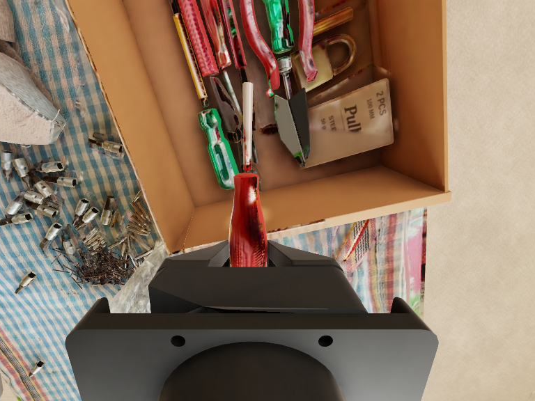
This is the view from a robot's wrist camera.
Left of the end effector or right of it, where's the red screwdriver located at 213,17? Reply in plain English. Measured against the claw, the red screwdriver located at 213,17 lies left.
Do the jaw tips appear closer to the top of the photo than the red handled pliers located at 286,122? No.
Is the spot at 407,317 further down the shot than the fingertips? Yes.
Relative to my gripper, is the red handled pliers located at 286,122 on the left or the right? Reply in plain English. Compared with the jaws, the red handled pliers located at 286,122 are off to the right.
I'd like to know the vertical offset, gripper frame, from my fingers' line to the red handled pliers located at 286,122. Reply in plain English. In the end effector's frame, the red handled pliers located at 286,122's up/down displacement from the approach line is 83 mm up.
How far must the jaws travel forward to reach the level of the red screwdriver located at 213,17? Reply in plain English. Moving straight along its axis, the tool tip reaches the level of the red screwdriver located at 213,17 after 94 mm.
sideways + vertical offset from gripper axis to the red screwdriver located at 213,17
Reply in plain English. To center the red screwdriver located at 213,17 on the tool axis, the gripper moves 30 mm left and 169 mm up.
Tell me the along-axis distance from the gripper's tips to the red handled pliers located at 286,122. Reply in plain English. To be level with the red handled pliers located at 286,122, the gripper must still advance 88 mm.
